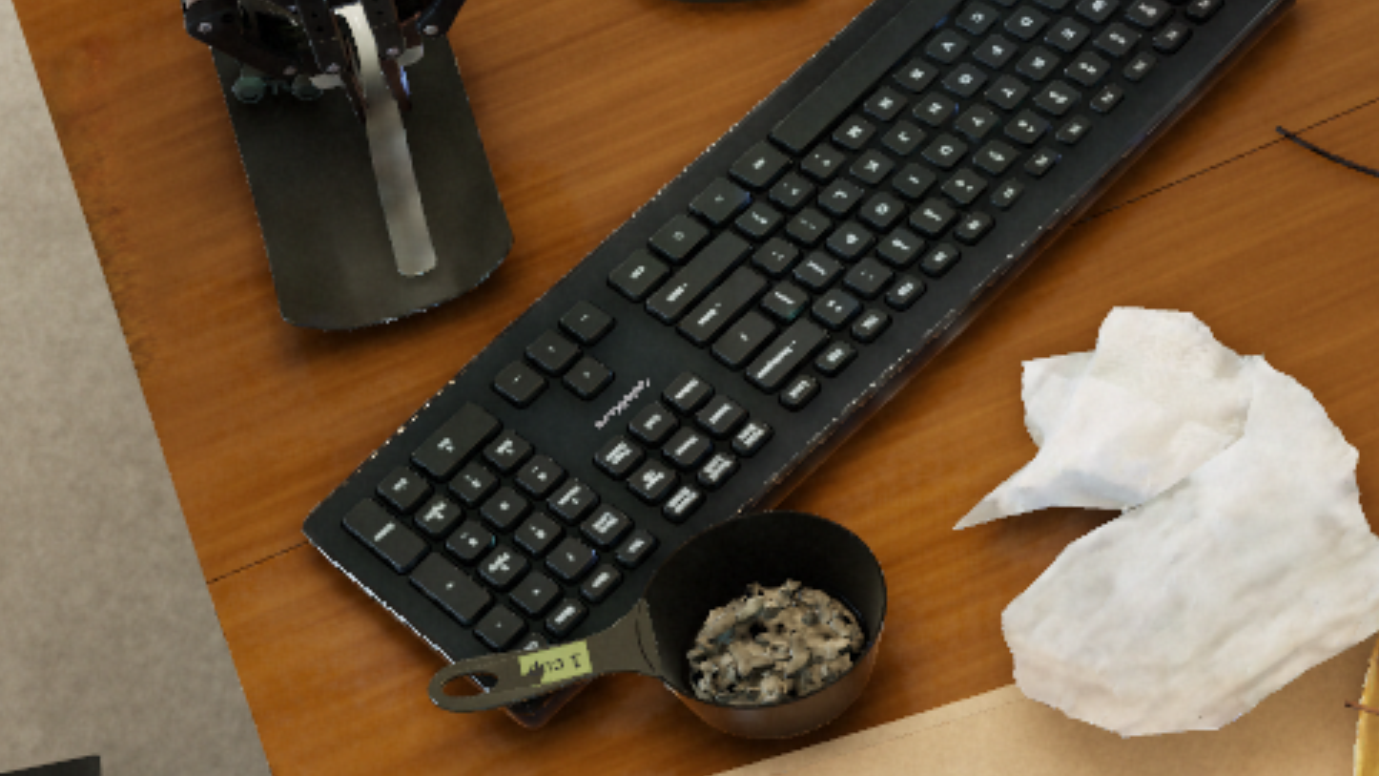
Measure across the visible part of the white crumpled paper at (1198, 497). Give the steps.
Physical size: about 14.5 cm
Endpoints: (1001, 619), (1328, 418)
Apparent size = sqrt((1328 - 1001)^2 + (619 - 418)^2) = 384 px
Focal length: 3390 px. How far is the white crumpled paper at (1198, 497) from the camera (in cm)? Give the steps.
Distance from the camera = focal length * physical size / apparent size = 3390 * 14.5 / 384 = 128.0 cm
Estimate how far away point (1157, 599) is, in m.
1.214
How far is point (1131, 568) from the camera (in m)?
1.230
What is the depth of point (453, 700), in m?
1.244
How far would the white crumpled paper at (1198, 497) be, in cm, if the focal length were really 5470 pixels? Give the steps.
Distance from the camera = focal length * physical size / apparent size = 5470 * 14.5 / 384 = 206.5 cm
